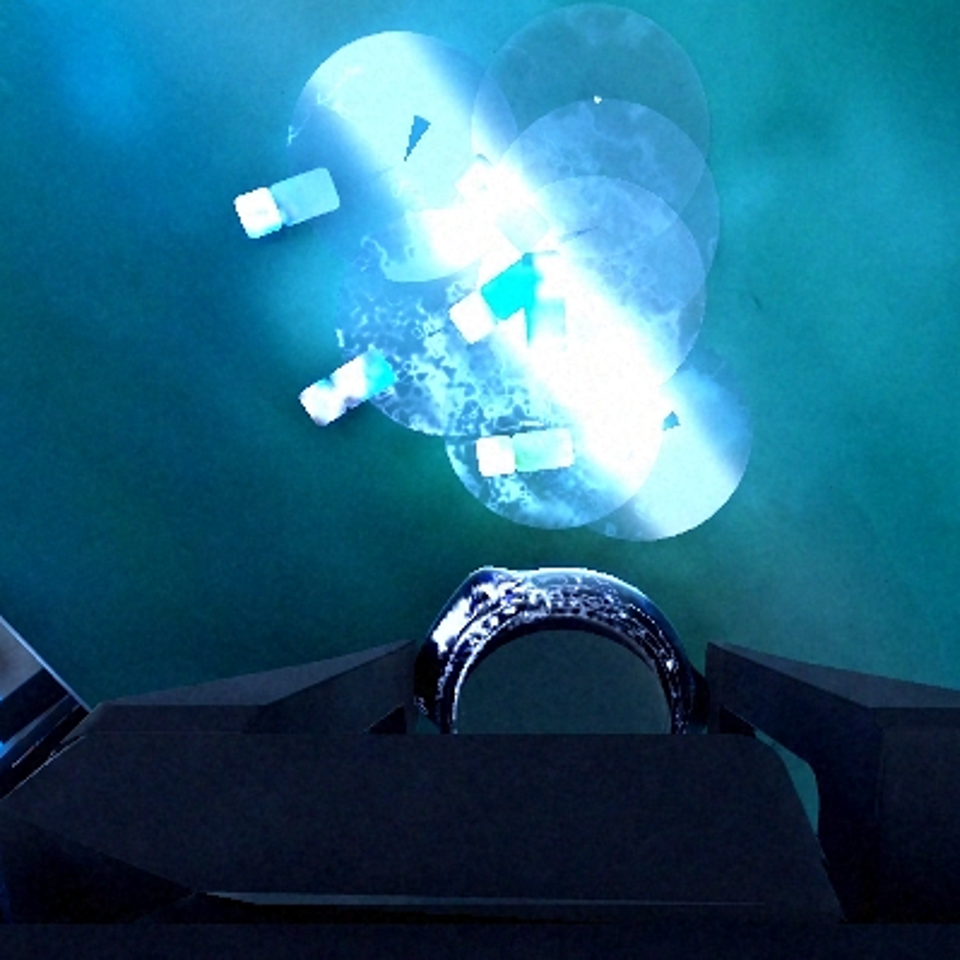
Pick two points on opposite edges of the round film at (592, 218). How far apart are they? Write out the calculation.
True size ≈ 4.4 cm
Opposite edges: (483, 220), (719, 217)
Size in pixels = √((719 - 483)² + (220 - 217)²) = 236 px
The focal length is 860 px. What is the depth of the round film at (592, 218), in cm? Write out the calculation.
Distance from the camera = focal length × true size / size in pixels = 860 × 4.4 / 236 = 16.0 cm
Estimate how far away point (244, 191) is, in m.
0.17
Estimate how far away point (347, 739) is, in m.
0.08
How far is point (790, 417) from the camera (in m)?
0.17
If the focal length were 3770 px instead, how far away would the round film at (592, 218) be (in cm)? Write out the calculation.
Distance from the camera = focal length × true size / size in pixels = 3770 × 4.4 / 236 = 70.3 cm
